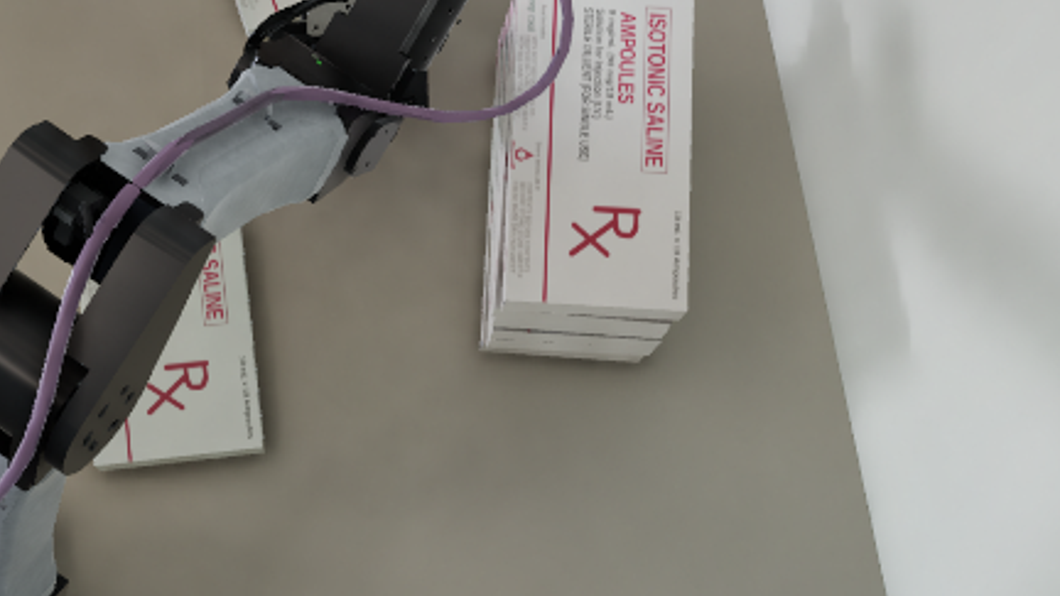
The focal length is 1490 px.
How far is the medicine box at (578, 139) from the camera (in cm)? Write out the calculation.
True size ≈ 11.3 cm
Endpoints: (508, 137), (688, 144)
Apparent size = √((688 − 508)² + (144 − 137)²) = 180 px
Depth = focal length × true size / apparent size = 1490 × 11.3 / 180 = 93.5 cm
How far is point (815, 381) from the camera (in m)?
1.06
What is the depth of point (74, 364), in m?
0.63
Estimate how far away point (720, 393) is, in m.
1.05
